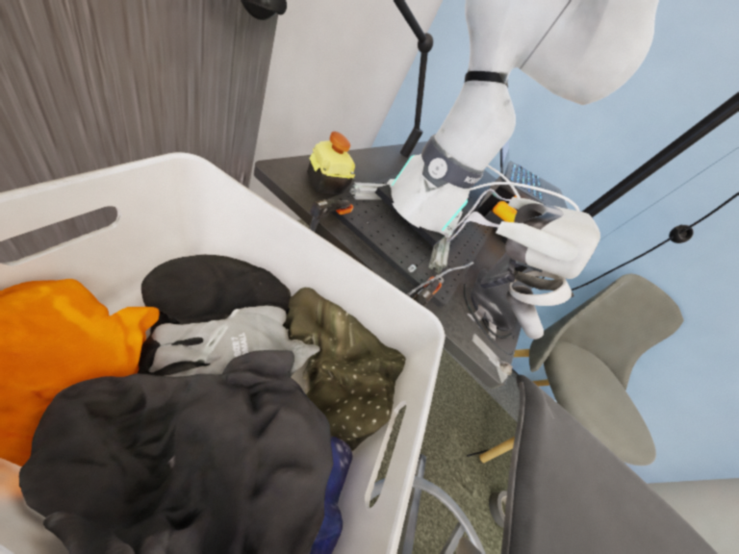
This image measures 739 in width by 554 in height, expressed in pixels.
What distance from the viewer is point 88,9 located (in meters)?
0.38

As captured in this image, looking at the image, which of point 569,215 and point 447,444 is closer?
point 569,215

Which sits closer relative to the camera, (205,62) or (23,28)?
(23,28)

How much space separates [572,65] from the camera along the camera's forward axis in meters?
0.35

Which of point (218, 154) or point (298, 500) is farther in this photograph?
point (218, 154)

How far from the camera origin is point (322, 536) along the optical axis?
23.3 centimetres

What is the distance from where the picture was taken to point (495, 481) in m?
1.15

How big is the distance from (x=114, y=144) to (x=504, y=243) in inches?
37.91

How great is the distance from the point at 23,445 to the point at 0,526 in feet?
0.38

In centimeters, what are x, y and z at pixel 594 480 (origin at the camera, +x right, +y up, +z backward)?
(34.6, -31.4, -41.3)

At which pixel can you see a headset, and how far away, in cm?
(558,241), 40.3 cm

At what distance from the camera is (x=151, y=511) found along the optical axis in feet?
0.62

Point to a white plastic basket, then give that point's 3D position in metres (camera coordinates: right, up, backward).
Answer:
(179, 213), at (-0.256, 0.086, -0.362)

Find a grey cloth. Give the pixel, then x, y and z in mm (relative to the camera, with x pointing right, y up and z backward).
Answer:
(232, 333), at (-160, -66, -312)

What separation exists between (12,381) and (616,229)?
5.243 feet

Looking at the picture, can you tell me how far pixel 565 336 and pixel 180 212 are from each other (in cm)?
154.5

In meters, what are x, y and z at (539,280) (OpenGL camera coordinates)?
(0.292, -0.006, -0.460)

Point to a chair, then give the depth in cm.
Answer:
(592, 371), 110.7 cm

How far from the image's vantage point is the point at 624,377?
3.912 feet

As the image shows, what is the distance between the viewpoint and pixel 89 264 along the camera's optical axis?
0.29 metres

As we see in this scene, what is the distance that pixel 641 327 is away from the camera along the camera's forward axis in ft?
3.77
